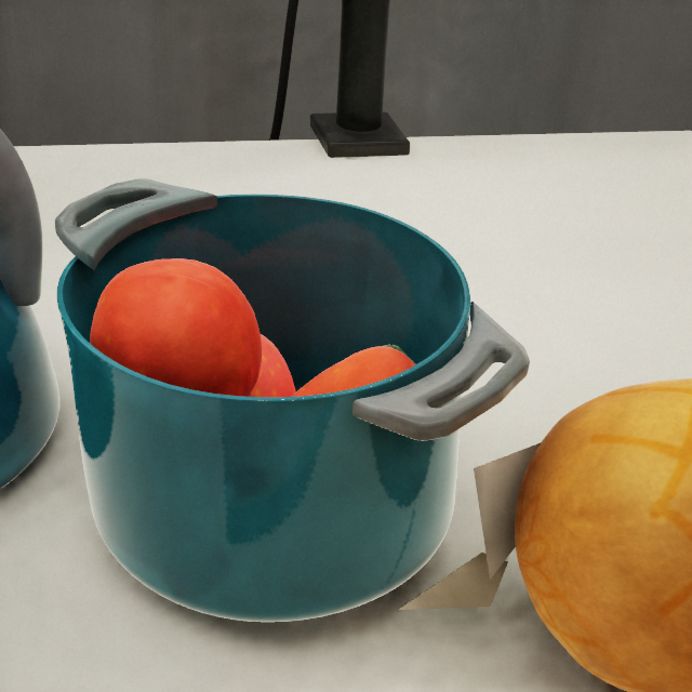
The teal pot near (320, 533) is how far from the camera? 288mm.
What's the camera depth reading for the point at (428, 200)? About 548mm from the camera.
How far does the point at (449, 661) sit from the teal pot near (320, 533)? Estimated: 56mm.
